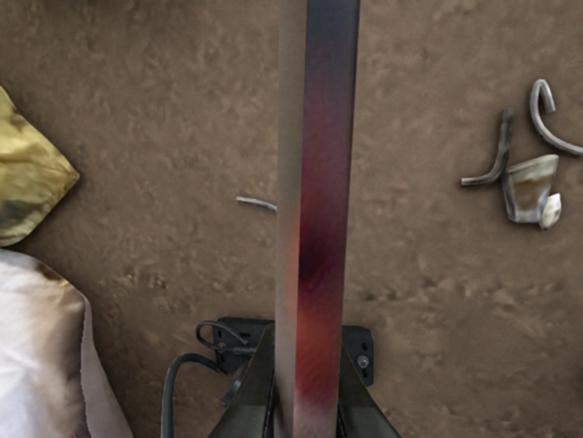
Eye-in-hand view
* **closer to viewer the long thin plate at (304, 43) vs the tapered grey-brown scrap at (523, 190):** The long thin plate
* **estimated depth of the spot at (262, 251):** 347 millimetres
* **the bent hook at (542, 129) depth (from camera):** 252 millimetres
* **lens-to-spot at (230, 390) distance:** 229 millimetres
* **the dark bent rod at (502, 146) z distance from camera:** 262 millimetres
